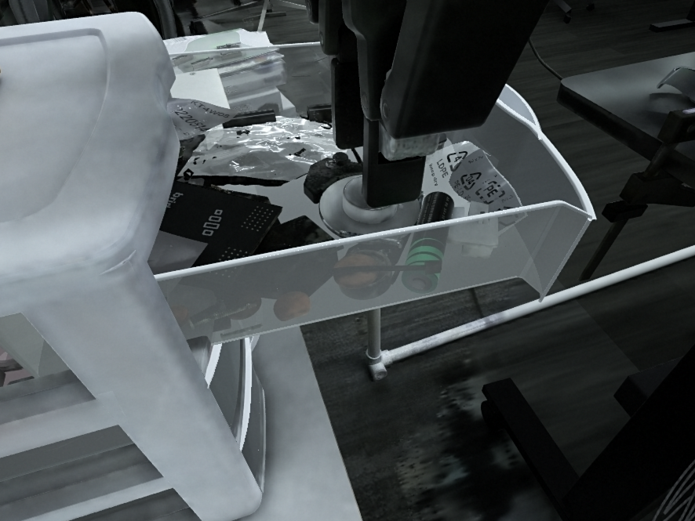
Of point (103, 490) and the black bar at (264, 117), nearest the camera position is point (103, 490).
The real-world distance between the black bar at (264, 117) and point (217, 45) is approximately 39 inches.
The 3D distance between point (103, 490) and point (405, 391) comes to 42 inches.
The scene depth at point (458, 49) is 4 inches.
In the comparison between point (378, 80) and point (551, 361), the closer to the camera is point (378, 80).
From the viewpoint of this photo, point (217, 45) is 43 inches away.
Between point (378, 80) and point (551, 361), the distance is 50 inches.
